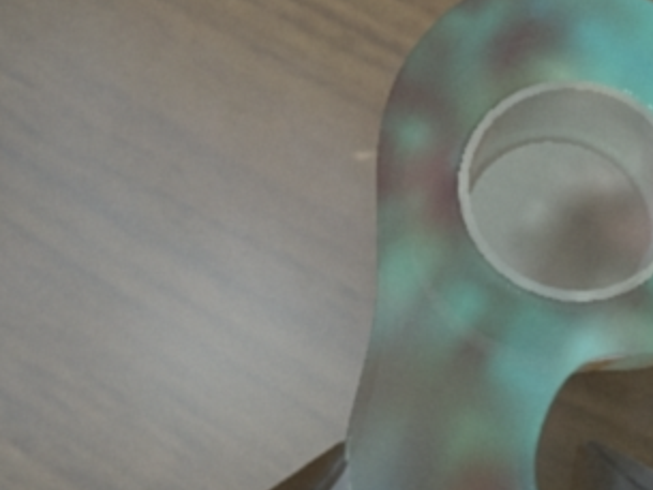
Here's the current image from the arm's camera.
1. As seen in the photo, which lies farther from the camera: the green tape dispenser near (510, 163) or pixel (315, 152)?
Pixel (315, 152)
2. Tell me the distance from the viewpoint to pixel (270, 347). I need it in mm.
157 mm
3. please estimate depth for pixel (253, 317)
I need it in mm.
159 mm
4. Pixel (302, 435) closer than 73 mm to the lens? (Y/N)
N
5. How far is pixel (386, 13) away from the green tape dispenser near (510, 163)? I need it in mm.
61 mm
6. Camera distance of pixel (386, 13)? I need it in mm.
164 mm
